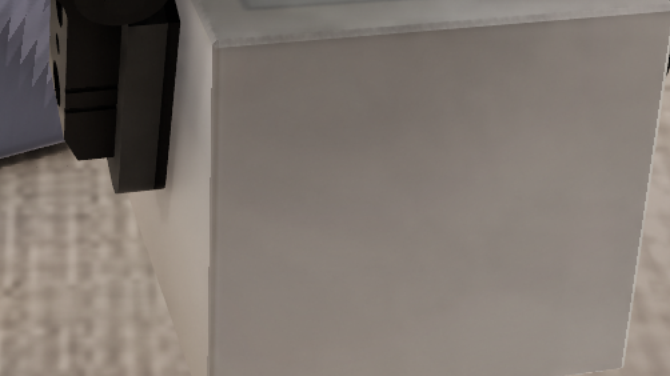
I'd like the distance from the camera to the point at [513, 216]. Answer: The point at [513, 216] sits about 27.1 centimeters away.
Work out how far the point at [490, 344] is from the camera's viewpoint. Answer: I'd say 28.1 centimeters.
Say the depth of the point at [282, 252]. Answer: Depth: 26.4 centimeters.
